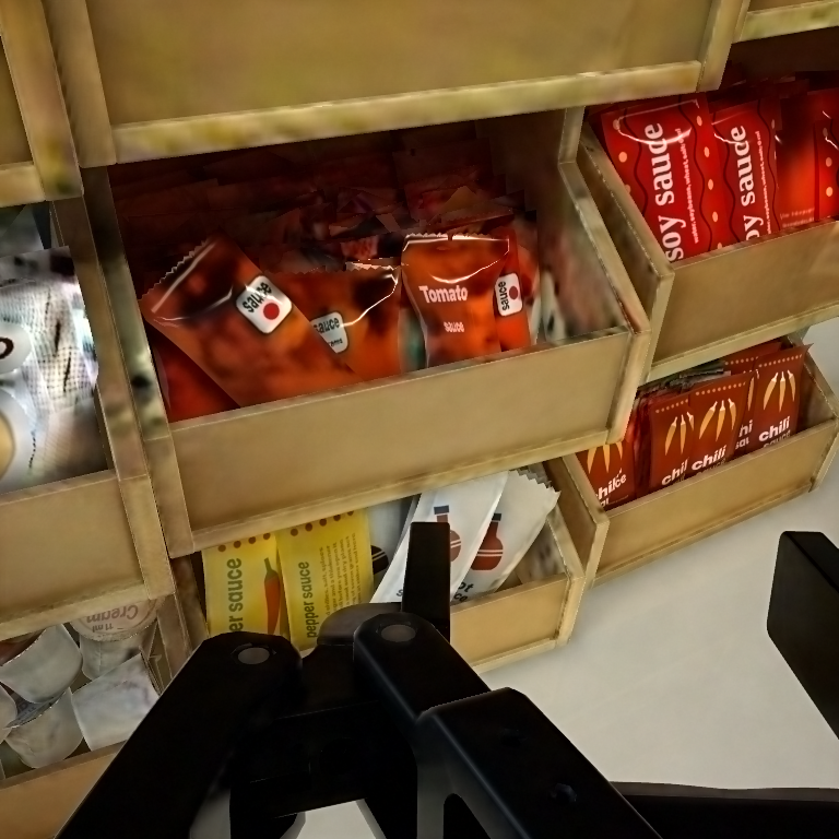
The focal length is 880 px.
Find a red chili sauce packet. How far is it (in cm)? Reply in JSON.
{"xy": [628, 477], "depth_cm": 44.0}
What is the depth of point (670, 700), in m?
0.39
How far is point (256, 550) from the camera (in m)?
0.33
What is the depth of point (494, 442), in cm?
29.8
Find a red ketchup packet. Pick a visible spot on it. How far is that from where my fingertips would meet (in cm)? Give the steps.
Where the fingertips would meet: pixel (603, 561), depth ≈ 16.9 cm
Red ketchup packet: pixel (261, 366), depth ≈ 26.6 cm
Ahead = object depth - fingertip depth = 26.6 - 16.9 = 9.7 cm
Right of the fingertips ≈ -8.3 cm
Down from the fingertips ≈ -4.3 cm
Straight-line distance = √(ahead² + right² + down²) = √(9.7² + (-8.3)² + (-4.3)²) = 13.5 cm
